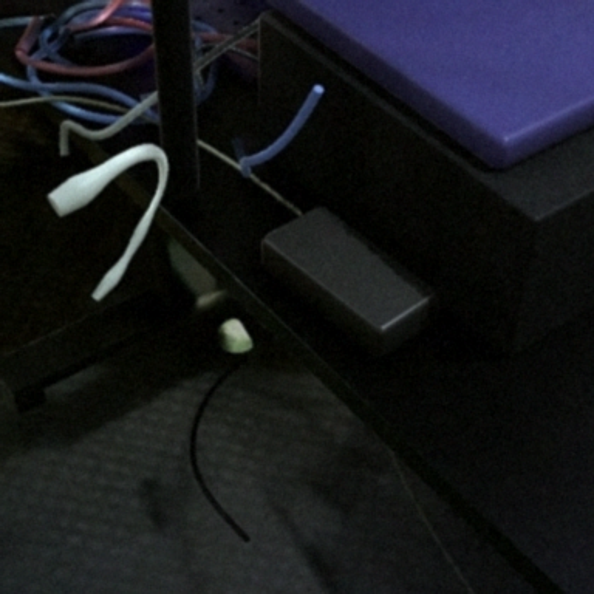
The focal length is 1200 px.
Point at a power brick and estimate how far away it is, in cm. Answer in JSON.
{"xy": [359, 268], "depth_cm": 86.5}
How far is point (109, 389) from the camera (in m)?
1.774
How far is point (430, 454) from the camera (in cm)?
78.6
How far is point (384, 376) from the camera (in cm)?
83.2
